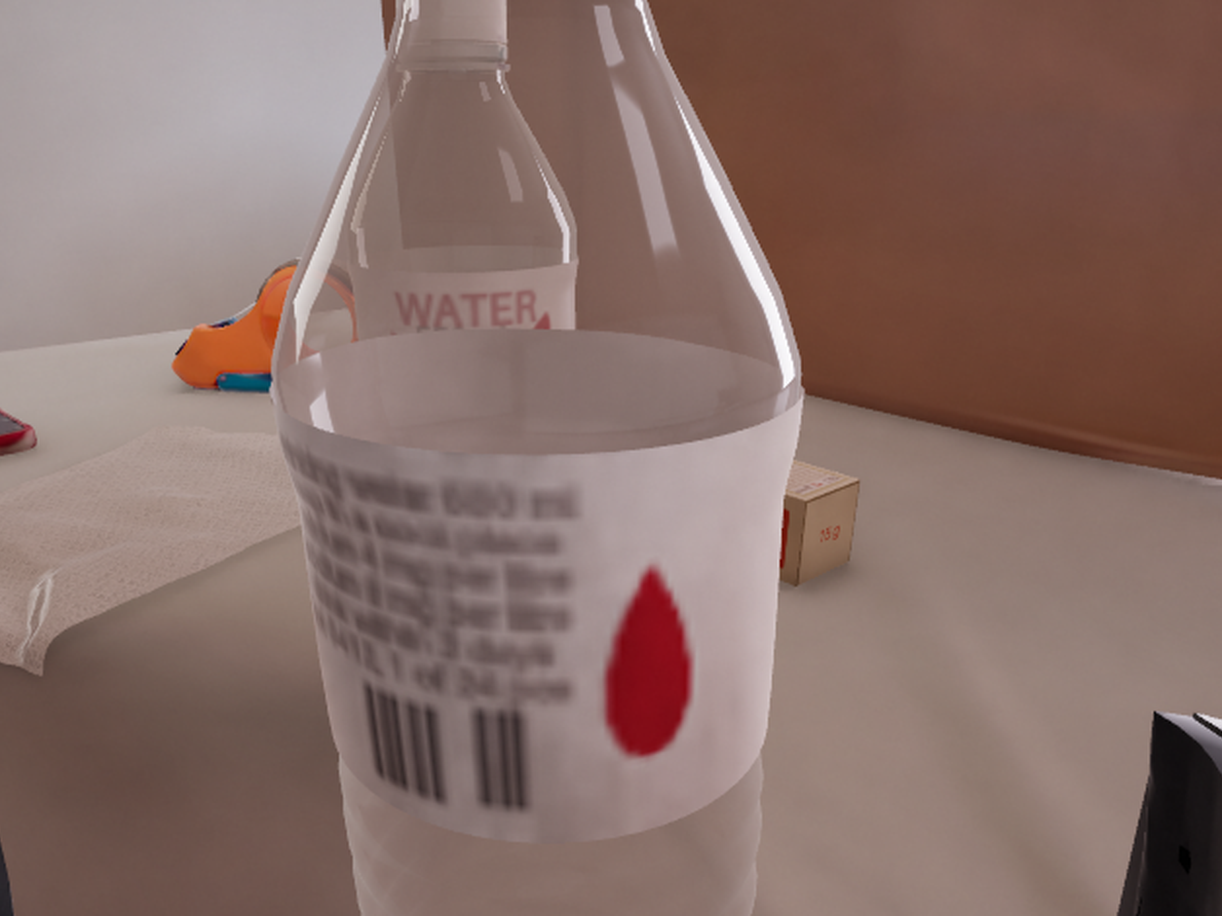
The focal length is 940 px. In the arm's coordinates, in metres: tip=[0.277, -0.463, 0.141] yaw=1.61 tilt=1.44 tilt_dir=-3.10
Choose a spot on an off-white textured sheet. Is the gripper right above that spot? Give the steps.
Off-white textured sheet: pixel (184, 497)
Where the gripper would land: below the picture
Offset right in the picture ≈ -0.196 m
Offset up in the picture ≈ 0.382 m
Picture right, in the arm's axes = (cos(yaw), sin(yaw)) = (cos(1.61), sin(1.61)) = (-0.039, 0.999)
Picture up, in the arm's axes = (-sin(yaw), cos(yaw)) = (-0.999, -0.039)
Move = offset right * picture right + offset up * picture up = -0.196 * (-0.039, 0.999) + 0.382 * (-0.999, -0.039) = (-0.374, -0.211) m
Goal = tip + move = (0.277, -0.463) + (-0.374, -0.211) = (-0.097, -0.674) m
Distance to move = sqrt((-0.374)^2 + (-0.211)^2) = 0.429 m
Lined up (within 0.02 m)? 0.429 >= 0.02, so no
